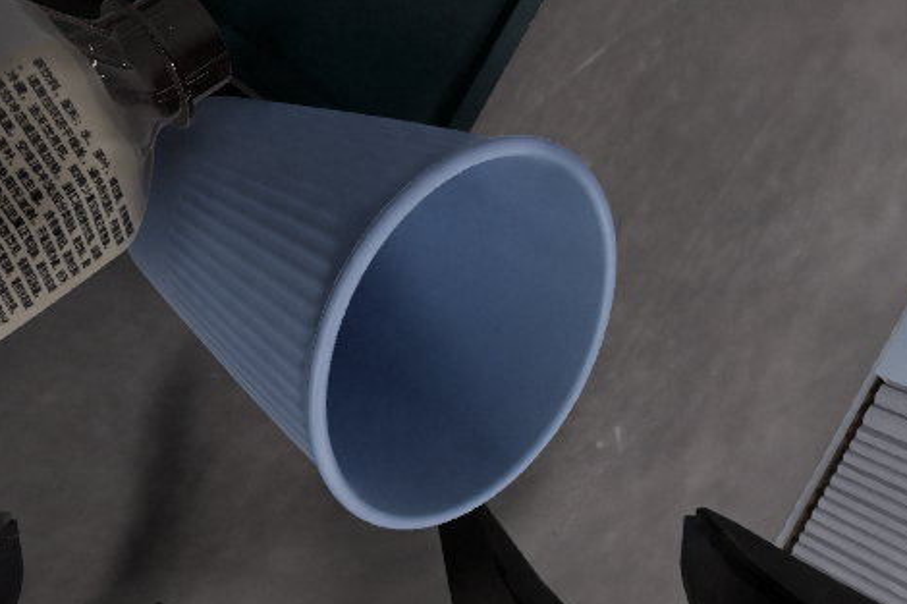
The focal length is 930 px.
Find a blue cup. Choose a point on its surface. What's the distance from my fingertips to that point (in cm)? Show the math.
Where the fingertips would meet: pixel (367, 567), depth ≈ 12.3 cm
Blue cup: pixel (305, 240), depth ≈ 17.0 cm
Ahead = object depth − fingertip depth = 17.0 − 12.3 = 4.7 cm
Right of the fingertips ≈ -1.1 cm
Down from the fingertips ≈ -4.6 cm
Distance = √(ahead² + right² + down²) = √(4.7² + (-1.1)² + (-4.6)²) = 6.7 cm
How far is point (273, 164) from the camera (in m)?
0.191
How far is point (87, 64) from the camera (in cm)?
17.4
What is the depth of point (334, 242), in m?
0.164
